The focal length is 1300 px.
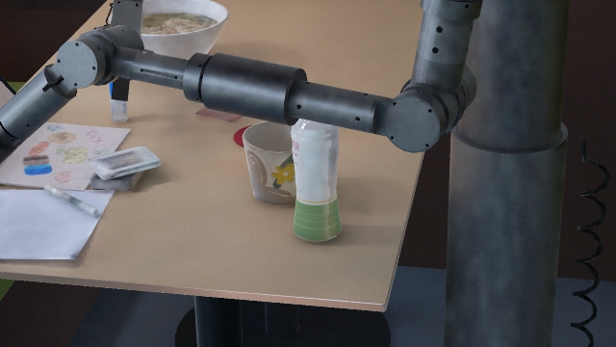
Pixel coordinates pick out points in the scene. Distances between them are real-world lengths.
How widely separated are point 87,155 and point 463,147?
0.601m

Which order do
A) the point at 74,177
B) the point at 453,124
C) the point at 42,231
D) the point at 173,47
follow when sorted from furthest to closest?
the point at 173,47, the point at 74,177, the point at 42,231, the point at 453,124

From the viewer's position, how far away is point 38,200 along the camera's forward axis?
1854 mm

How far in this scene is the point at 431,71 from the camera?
1.273 meters

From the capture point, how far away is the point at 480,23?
164.6 centimetres

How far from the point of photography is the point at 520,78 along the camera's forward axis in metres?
1.654

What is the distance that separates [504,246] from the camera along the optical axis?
1.750 m

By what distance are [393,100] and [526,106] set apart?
0.457 m

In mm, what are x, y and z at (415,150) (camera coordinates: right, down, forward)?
(105, -22, 1271)

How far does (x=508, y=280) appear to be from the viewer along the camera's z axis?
177.3 cm

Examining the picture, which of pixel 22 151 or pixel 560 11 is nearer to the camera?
pixel 560 11

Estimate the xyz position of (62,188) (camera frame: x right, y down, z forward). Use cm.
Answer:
(-35.7, 2.2, 188.0)

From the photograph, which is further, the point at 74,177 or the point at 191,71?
the point at 74,177

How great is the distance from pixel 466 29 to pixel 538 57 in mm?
412

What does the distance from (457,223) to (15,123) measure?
25.99 inches

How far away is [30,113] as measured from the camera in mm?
1382

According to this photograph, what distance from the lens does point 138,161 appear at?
190.1cm
